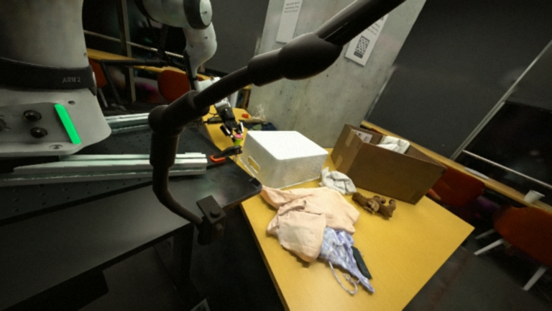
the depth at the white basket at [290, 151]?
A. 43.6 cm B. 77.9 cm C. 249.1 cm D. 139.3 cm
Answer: B
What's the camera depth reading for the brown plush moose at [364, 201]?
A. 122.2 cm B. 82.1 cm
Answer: B
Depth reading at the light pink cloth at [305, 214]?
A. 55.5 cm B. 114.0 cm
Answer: A
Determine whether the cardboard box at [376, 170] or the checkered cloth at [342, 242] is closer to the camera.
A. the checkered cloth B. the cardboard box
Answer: A
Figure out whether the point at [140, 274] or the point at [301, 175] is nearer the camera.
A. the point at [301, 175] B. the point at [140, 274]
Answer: A
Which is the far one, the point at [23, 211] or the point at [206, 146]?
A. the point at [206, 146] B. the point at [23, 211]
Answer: A
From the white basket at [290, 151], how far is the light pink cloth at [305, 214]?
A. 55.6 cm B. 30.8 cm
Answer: B
